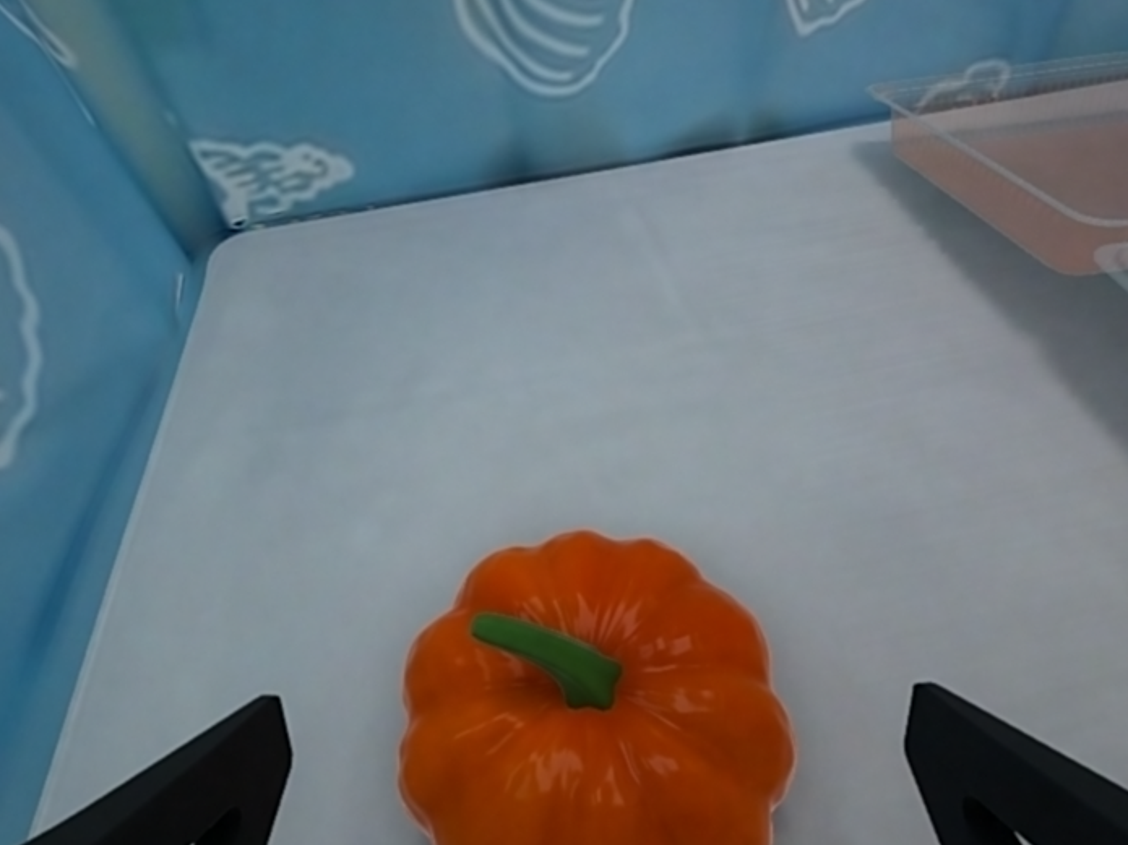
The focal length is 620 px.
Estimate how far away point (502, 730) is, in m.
0.12
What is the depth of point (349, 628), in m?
0.20
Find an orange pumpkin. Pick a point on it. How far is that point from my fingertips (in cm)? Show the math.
Where the fingertips would meet: pixel (594, 719), depth ~ 9.9 cm
Orange pumpkin: pixel (654, 753), depth ~ 11.8 cm
Ahead = object depth - fingertip depth = 11.8 - 9.9 = 1.9 cm
Right of the fingertips ~ 1.2 cm
Down from the fingertips ~ 1.6 cm
Total distance = sqrt(ahead**2 + right**2 + down**2) = sqrt(1.9**2 + 1.2**2 + 1.6**2) = 2.8 cm
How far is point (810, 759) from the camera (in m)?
0.16
